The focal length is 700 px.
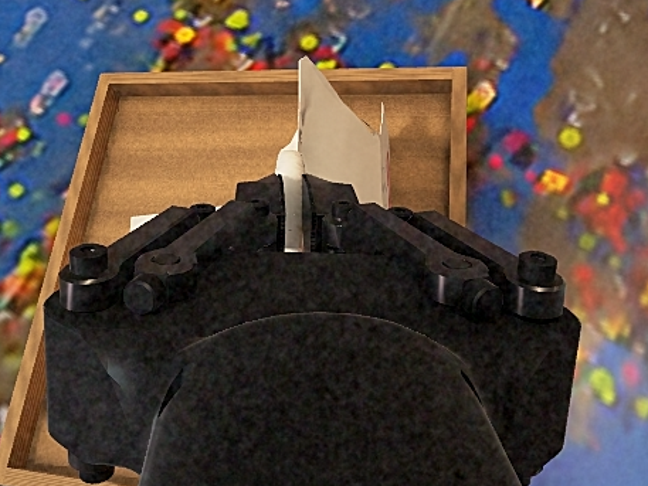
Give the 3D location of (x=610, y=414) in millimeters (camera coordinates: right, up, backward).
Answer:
(130, -76, -348)

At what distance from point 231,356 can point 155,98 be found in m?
0.377

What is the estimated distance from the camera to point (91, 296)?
0.116 metres

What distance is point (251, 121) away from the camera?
1.379ft

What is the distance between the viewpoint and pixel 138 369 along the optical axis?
4.26 inches

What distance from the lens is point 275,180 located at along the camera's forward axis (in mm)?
204

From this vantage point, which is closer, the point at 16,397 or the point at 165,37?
the point at 16,397

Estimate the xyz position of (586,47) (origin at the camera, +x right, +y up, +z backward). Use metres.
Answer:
(0.152, 0.115, -0.404)

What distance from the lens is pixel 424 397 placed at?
0.273 ft

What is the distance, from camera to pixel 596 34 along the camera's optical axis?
0.406 m

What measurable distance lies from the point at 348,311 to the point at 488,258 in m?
0.029

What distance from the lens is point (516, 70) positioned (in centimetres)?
40.8

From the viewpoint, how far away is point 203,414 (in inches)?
3.28

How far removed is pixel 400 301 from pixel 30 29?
460 millimetres
